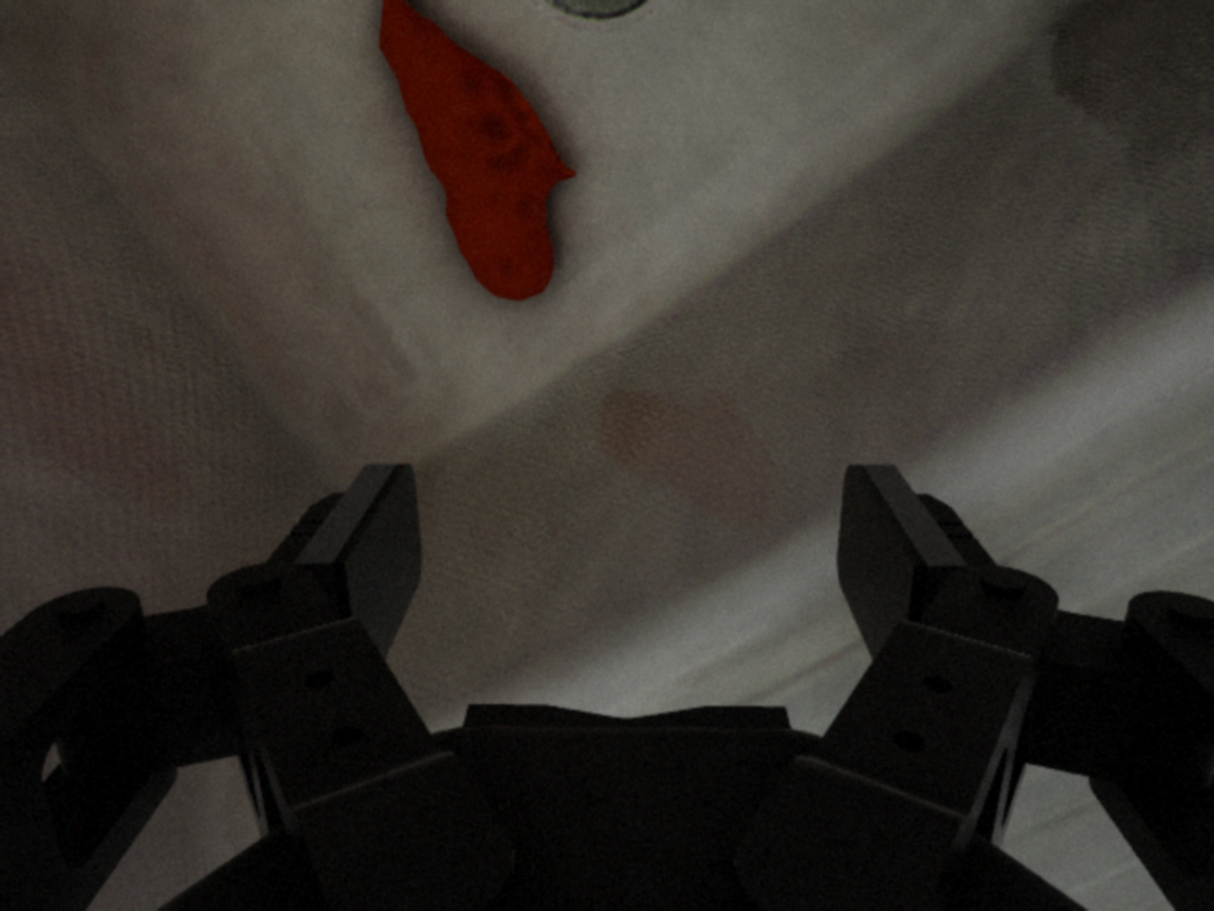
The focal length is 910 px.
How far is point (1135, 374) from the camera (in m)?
0.20
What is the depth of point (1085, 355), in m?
0.21
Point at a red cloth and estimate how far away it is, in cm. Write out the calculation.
Position in the image: (484, 198)
Edge pixels: (449, 38), (546, 284)
Size in pixels = sqrt((546 - 449)**2 + (284 - 38)**2) = 264 px
Physical size ~ 10.0 cm
Depth = focal length * physical size / size in pixels = 910 * 10.0 / 264 = 34.5 cm
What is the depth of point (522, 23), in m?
0.36
